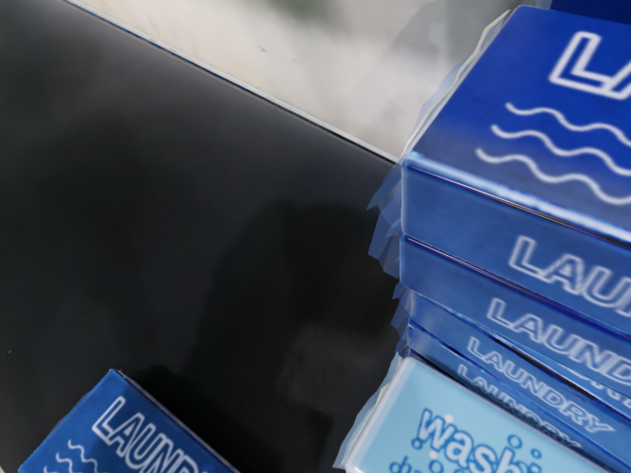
Seen from the camera, point (564, 60) lies at a depth of 4.0 in.
Of the pair point (582, 419) and point (627, 57), the one farther out is point (582, 419).
The depth at point (451, 118) is 3.9 in.
Between point (548, 456) and point (574, 340), the more distant from the lens is point (548, 456).
Point (567, 291) is at a depth of 3.8 in.
